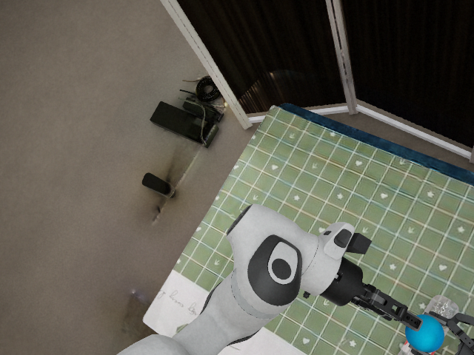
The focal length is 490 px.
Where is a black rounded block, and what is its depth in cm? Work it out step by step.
Position in the image: (152, 180)
Edge pixels: (143, 178), (175, 194)
Size in the image = √((175 - 143)² + (194 - 178)²) = 36 px
Physical size ≈ 17.0 cm
Depth = focal length · physical size / size in the image = 490 · 17.0 / 36 = 231.4 cm
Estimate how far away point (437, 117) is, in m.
1.753
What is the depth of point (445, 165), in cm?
118.8
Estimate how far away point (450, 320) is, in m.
0.831
